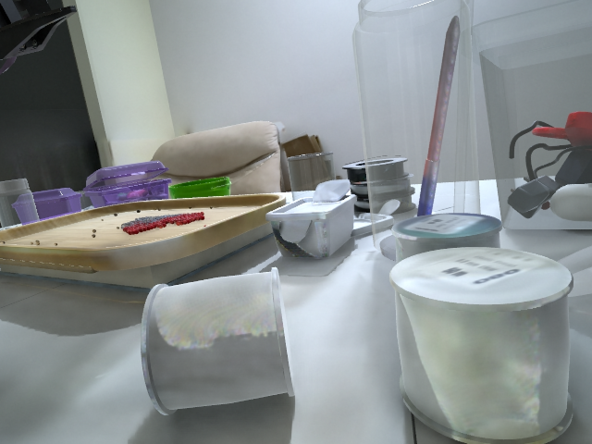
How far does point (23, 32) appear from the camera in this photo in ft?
1.186

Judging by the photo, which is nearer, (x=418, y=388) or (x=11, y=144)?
(x=418, y=388)

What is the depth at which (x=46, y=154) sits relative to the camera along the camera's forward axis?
1.947m

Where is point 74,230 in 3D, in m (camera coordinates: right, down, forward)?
(-0.250, 0.010, 0.437)

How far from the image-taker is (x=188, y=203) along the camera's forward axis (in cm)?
49.0

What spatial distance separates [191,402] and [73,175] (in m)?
2.263

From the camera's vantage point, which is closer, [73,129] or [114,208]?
[114,208]

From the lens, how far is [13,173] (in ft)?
5.970

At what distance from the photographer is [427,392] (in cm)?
12.3

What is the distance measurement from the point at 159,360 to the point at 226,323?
25mm

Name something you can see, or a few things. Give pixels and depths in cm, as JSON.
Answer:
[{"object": "white plastic case", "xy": [326, 214], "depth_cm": 29.8}, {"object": "wooden tray", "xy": [111, 240], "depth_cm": 35.1}]

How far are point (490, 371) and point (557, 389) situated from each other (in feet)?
0.073

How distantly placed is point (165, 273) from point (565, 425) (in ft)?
0.829

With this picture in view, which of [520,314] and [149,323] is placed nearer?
[520,314]

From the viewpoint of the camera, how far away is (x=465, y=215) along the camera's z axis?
20.0cm

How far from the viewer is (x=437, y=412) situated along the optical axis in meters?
0.123

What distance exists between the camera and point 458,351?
11.2 centimetres

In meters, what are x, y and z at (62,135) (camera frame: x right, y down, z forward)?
(-1.215, -0.449, 2.014)
